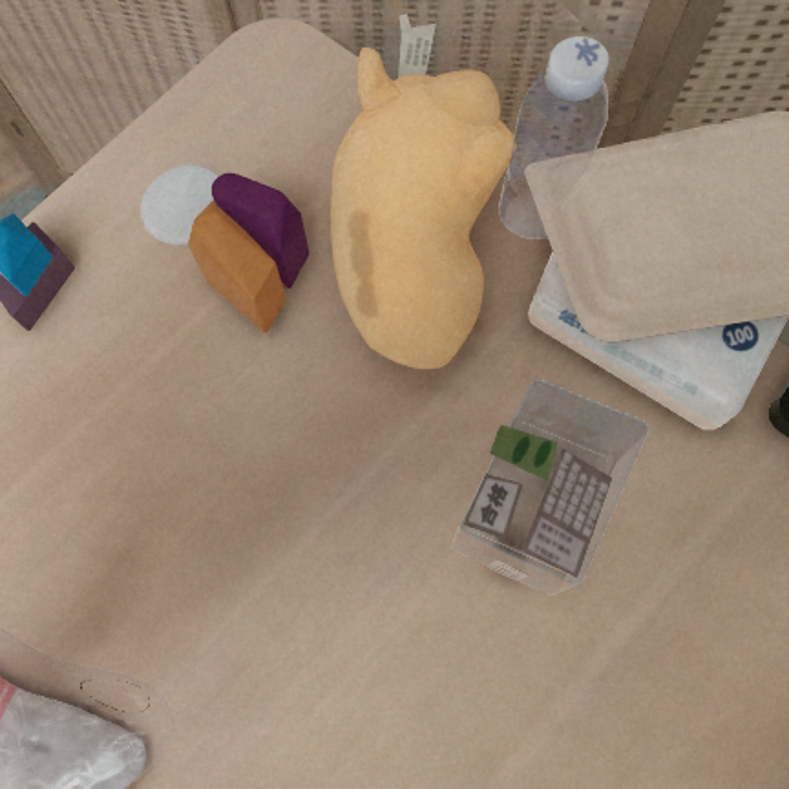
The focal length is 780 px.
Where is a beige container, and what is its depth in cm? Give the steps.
Pixel: (707, 214)
Opposite edges: (683, 129), (725, 324)
Apparent size = √((725 − 683)² + (324 − 129)²) = 199 px
Actual size ≈ 13.1 cm
Distance from the camera = focal length × actual size / apparent size = 780 × 13.1 / 199 = 51.3 cm
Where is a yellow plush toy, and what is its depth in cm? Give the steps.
Pixel: (402, 189)
Opposite edges: (332, 176), (483, 206)
Apparent size = √((483 − 332)² + (206 − 176)²) = 154 px
Actual size ≈ 10.6 cm
Distance from the camera = focal length × actual size / apparent size = 780 × 10.6 / 154 = 53.7 cm
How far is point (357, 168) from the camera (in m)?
0.538
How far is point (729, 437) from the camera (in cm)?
51.5
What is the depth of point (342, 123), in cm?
63.7
